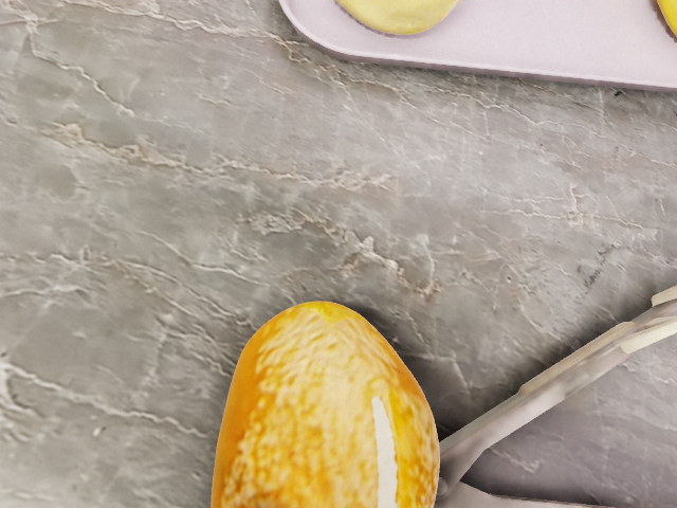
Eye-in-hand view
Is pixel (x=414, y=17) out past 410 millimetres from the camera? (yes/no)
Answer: No
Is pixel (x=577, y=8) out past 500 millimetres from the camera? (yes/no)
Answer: No
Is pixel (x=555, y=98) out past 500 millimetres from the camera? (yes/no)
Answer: No
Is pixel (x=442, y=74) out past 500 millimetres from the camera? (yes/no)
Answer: No
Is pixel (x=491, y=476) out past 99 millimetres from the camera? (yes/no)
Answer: Yes
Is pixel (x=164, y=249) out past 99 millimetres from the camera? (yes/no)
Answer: Yes
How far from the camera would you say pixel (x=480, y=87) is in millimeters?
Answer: 244 millimetres
